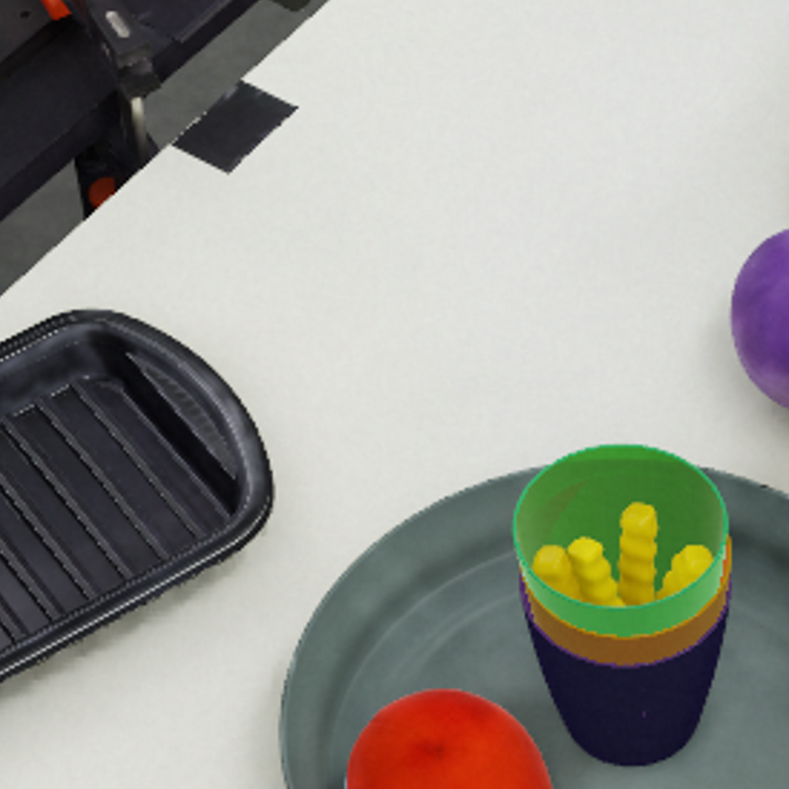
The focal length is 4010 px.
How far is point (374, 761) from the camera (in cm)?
145.8
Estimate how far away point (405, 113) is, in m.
1.79
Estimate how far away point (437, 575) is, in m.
1.59
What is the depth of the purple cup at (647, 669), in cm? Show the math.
Real size ≈ 6.4 cm
Edge pixels: (539, 668), (713, 670)
Size in the image = √((713 − 539)² + (670 − 668)²) = 174 px
Distance from the camera = focal length × real size / size in the image = 4010 × 6.4 / 174 = 147.5 cm
